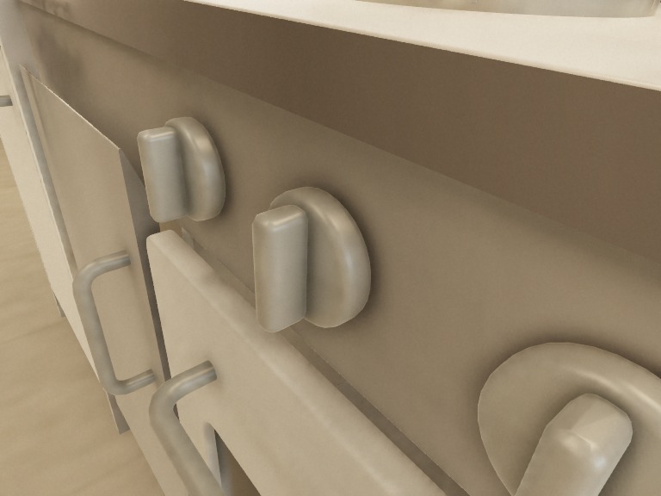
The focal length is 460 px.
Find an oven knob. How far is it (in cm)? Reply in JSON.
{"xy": [312, 228], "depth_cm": 10.7}
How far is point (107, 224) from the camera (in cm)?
27.0
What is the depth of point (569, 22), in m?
0.118
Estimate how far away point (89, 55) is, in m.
0.237
